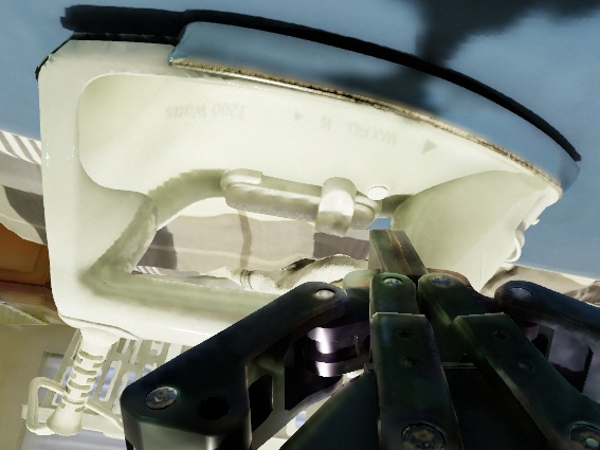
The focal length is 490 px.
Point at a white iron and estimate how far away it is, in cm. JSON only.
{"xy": [308, 123], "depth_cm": 19.8}
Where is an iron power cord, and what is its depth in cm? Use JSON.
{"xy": [92, 340], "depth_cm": 20.1}
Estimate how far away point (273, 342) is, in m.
0.103
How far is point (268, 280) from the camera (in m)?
0.580
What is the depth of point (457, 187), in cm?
22.0
